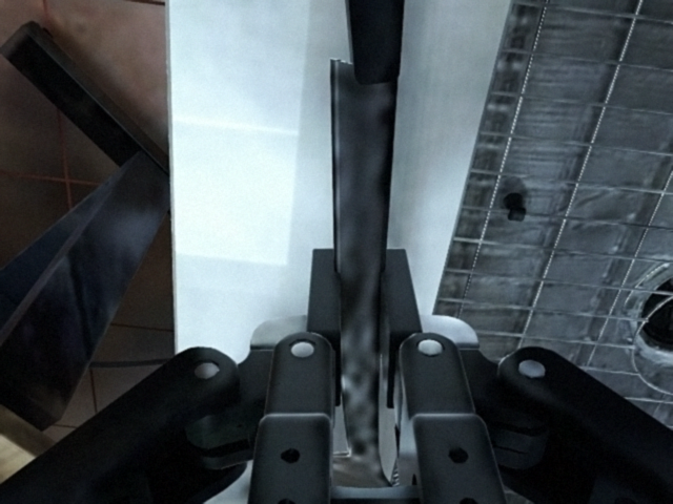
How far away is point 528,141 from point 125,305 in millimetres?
1117

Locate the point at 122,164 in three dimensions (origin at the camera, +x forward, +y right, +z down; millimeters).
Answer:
(1061, -361, -148)

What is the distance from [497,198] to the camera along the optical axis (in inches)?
17.75

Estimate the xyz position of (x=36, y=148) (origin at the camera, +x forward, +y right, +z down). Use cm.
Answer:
(117.0, -55.8, -19.3)

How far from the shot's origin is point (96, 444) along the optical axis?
10.2 centimetres

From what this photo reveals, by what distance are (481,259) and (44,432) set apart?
4.787ft

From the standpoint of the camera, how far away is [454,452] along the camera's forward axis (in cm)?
9.6

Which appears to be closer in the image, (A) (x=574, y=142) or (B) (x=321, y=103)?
(B) (x=321, y=103)

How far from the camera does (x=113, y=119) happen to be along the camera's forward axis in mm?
1019

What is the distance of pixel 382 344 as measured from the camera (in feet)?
0.498

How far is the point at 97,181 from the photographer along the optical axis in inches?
47.33

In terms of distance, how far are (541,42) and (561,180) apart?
9.1 cm

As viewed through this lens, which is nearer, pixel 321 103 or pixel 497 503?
pixel 497 503

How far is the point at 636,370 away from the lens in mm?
513

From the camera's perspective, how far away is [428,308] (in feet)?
0.703

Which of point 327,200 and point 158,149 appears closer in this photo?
point 327,200

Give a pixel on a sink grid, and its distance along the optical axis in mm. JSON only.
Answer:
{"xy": [518, 211], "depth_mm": 434}

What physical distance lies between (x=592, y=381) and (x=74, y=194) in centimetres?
124.4
